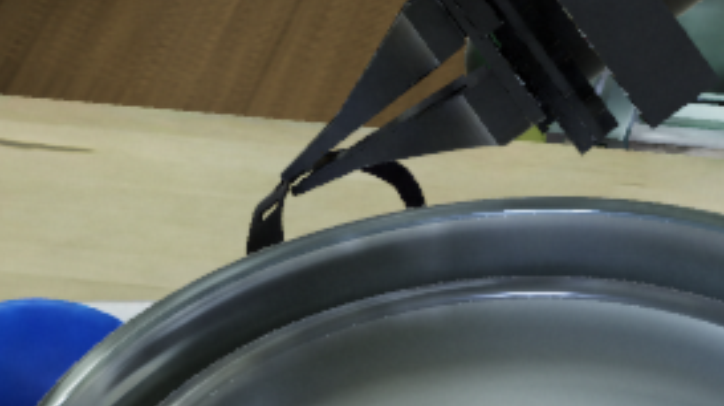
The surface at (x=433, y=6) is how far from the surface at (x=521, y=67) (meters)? 0.034 m or so.
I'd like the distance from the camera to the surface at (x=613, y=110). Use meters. Close to 1.823 m.
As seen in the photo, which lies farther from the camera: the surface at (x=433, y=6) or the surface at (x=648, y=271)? The surface at (x=433, y=6) is the more distant one.
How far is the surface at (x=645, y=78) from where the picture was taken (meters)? About 1.130 m.
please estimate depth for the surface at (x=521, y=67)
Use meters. Roughly 1.184 m.
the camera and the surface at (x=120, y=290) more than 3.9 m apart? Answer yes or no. No.
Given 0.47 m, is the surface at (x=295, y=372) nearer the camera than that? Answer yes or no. No.
